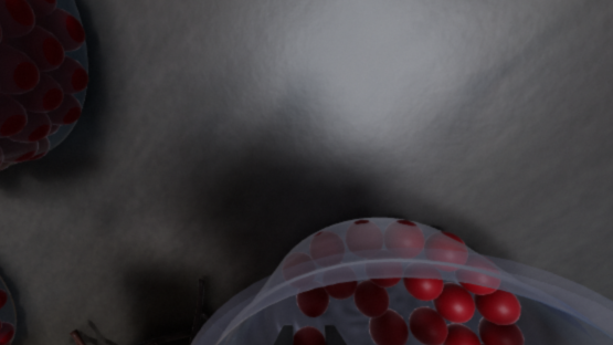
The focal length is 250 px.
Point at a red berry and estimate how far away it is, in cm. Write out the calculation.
Location: (387, 335)
Endpoints: (372, 340), (406, 323)
Span in the image = sqrt((406 - 372)^2 + (340 - 323)^2) = 38 px
Physical span: about 1.4 cm
Depth = focal length * physical span / span in the image = 250 * 1.4 / 38 = 9.2 cm
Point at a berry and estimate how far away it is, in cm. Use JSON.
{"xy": [309, 342], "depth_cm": 9.1}
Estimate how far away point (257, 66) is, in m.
0.09
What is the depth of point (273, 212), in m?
0.10
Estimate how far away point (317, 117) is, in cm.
9.0
